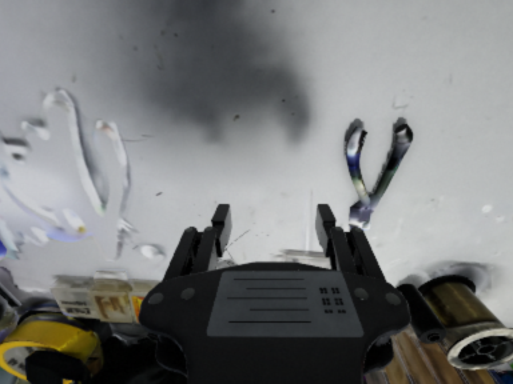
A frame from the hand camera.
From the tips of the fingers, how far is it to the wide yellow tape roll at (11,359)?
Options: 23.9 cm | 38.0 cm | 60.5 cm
38.0 cm
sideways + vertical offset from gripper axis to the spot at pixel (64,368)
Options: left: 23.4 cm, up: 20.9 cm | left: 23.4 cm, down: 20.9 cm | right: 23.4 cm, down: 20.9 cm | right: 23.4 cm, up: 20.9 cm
left: 23.4 cm, down: 20.9 cm
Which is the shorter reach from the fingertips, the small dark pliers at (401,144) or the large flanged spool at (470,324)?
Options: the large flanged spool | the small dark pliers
the small dark pliers
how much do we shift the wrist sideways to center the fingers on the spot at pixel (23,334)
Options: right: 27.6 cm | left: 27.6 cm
left: 27.6 cm
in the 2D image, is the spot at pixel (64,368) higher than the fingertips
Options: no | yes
no
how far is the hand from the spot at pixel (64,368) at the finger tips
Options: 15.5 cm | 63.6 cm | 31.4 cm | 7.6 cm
31.4 cm
